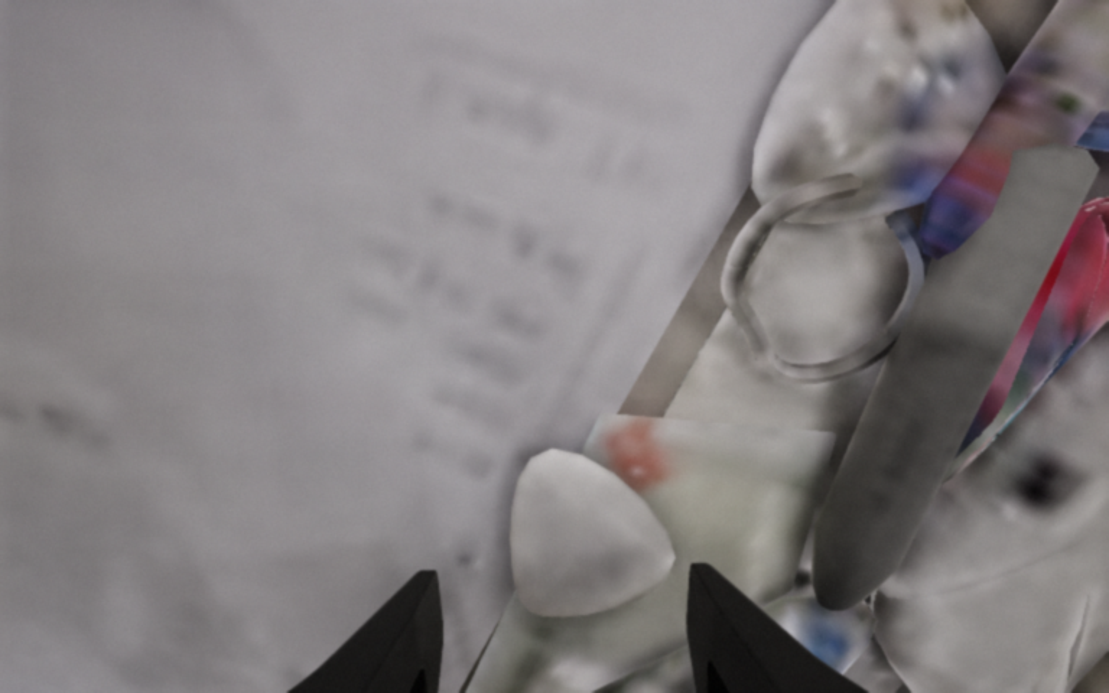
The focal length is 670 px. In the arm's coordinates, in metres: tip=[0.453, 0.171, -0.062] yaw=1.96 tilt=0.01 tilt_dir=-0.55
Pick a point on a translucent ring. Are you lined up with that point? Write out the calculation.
Translucent ring: at (748, 327)
Spot straight below the gripper: (563, 545)
Offset right in the image: about 0.030 m
Offset up in the image: about 0.042 m
Image right, in the arm's axes = (cos(yaw), sin(yaw)) = (cos(1.96), sin(1.96)) = (-0.379, 0.925)
Image up, in the arm's axes = (-sin(yaw), cos(yaw)) = (-0.925, -0.379)
Move = offset right * image right + offset up * image up = 0.030 * (-0.379, 0.925) + 0.042 * (-0.925, -0.379) = (-0.050, 0.012) m
Goal = tip + move = (0.453, 0.171) + (-0.050, 0.012) = (0.403, 0.183) m
Distance to move = sqrt((-0.050)^2 + 0.012^2) = 0.051 m
Lined up (within 0.02 m)? 0.051 >= 0.02, so no
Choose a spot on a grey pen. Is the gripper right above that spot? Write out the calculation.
Grey pen: at (975, 303)
Spot straight below the gripper: (563, 545)
Offset right in the image: about 0.061 m
Offset up in the image: about 0.048 m
Image right, in the arm's axes = (cos(yaw), sin(yaw)) = (cos(1.96), sin(1.96)) = (-0.379, 0.925)
Image up, in the arm's axes = (-sin(yaw), cos(yaw)) = (-0.925, -0.379)
Move = offset right * image right + offset up * image up = 0.061 * (-0.379, 0.925) + 0.048 * (-0.925, -0.379) = (-0.068, 0.038) m
Goal = tip + move = (0.453, 0.171) + (-0.068, 0.038) = (0.385, 0.209) m
Distance to move = sqrt((-0.068)^2 + 0.038^2) = 0.078 m
Lined up (within 0.02 m)? 0.078 >= 0.02, so no
